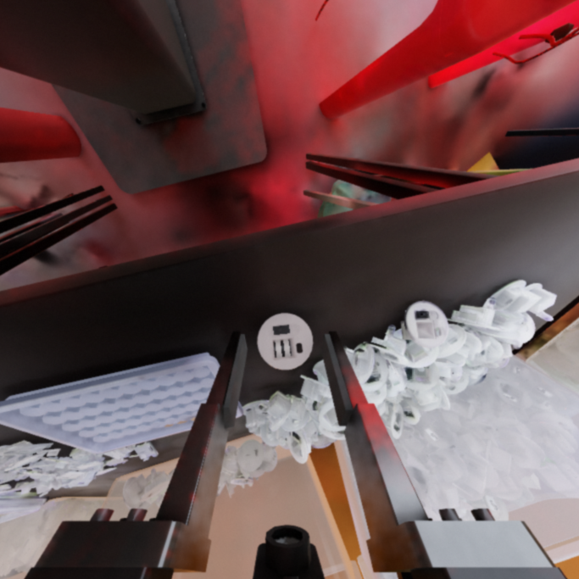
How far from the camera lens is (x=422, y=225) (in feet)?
0.353

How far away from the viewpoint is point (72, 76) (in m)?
0.232

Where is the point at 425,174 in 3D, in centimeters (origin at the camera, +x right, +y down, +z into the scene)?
(18.8, -15.7, 29.2)

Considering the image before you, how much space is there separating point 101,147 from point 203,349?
30.18 inches

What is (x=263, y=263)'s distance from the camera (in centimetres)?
9.5

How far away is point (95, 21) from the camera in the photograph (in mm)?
160

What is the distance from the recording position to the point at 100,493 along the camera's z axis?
0.238 metres

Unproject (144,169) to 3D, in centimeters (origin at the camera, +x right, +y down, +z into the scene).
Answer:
(-45.0, -36.1, 58.6)

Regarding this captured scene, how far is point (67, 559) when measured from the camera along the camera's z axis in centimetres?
3.1

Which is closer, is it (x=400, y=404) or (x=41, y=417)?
(x=41, y=417)

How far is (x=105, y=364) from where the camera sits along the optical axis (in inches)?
4.17

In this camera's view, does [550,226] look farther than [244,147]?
No

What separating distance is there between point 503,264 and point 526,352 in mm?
318

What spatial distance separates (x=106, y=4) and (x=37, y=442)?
0.339 m

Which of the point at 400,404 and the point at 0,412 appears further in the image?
the point at 400,404

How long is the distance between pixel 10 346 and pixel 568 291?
42.1cm

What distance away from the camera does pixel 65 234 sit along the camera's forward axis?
427mm

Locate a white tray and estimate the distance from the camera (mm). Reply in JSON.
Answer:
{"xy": [169, 398], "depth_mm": 131}
